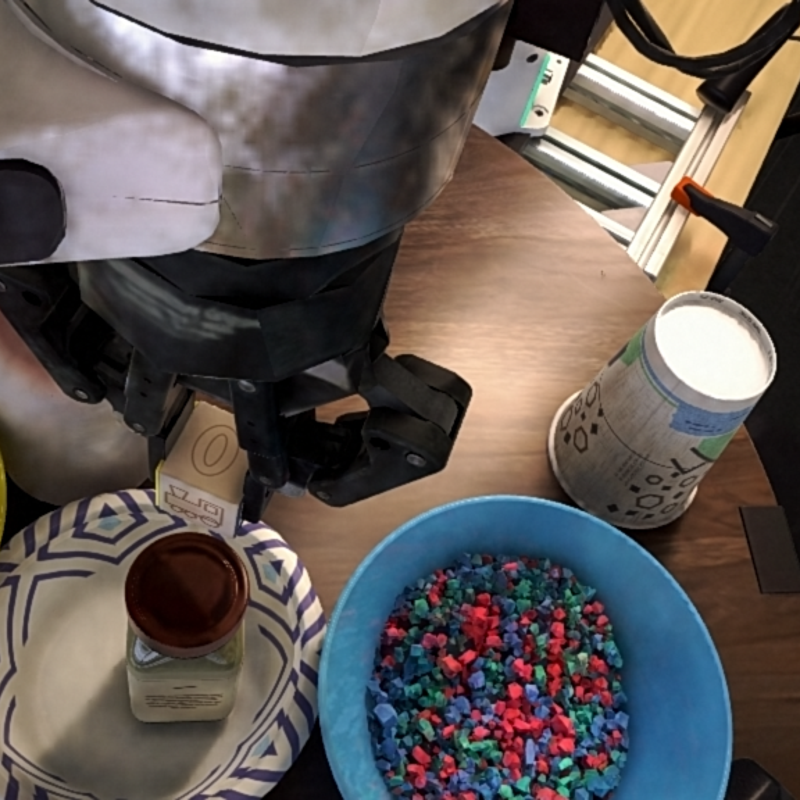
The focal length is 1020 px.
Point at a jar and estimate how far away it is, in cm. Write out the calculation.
Pixel: (178, 684)
Edge pixels: (128, 671), (241, 671)
Size in the image = 241 - 128 = 113 px
Physical size ≈ 4.2 cm
Distance = focal length · physical size / size in the image = 1020 · 4.2 / 113 = 37.9 cm
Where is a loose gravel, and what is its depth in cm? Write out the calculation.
Pixel: (475, 631)
Edge pixels: (372, 676), (619, 676)
Size in the image = 619 - 372 = 247 px
Physical size ≈ 11.7 cm
Distance = focal length · physical size / size in the image = 1020 · 11.7 / 247 = 48.3 cm
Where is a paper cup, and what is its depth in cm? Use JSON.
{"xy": [700, 386], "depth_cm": 46.3}
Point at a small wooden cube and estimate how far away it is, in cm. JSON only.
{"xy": [204, 454], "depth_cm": 33.3}
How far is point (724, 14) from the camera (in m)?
1.212
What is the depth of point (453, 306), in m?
0.593
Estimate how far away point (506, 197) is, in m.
0.646
